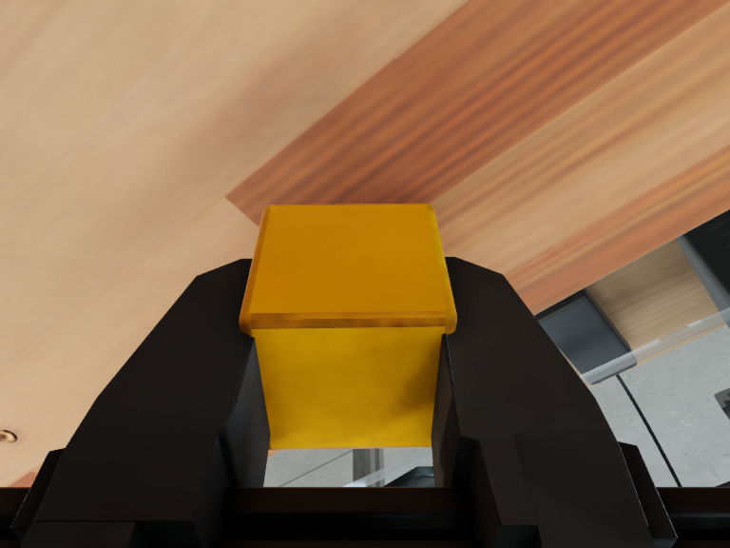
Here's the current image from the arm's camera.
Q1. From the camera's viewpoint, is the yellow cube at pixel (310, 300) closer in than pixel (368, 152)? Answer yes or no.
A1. yes

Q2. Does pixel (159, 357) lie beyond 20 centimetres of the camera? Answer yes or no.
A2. no

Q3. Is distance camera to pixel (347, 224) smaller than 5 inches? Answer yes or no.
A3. yes

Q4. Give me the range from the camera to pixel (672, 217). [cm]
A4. 13.8 centimetres

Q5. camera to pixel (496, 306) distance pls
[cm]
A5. 8.4 centimetres

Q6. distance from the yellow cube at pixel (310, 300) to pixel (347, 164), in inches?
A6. 2.2 inches

